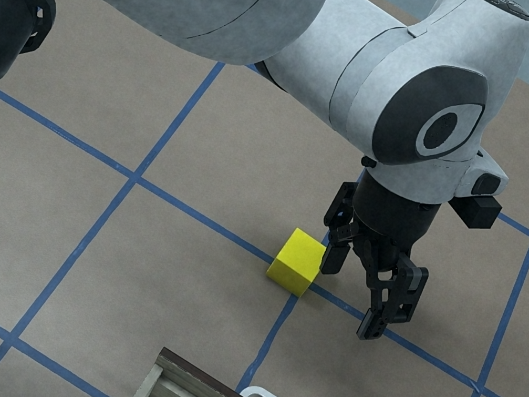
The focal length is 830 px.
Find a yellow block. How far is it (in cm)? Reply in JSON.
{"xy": [302, 265], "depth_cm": 94.2}
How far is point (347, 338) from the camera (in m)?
0.97
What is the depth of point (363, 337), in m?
0.80
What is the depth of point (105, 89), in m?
1.05
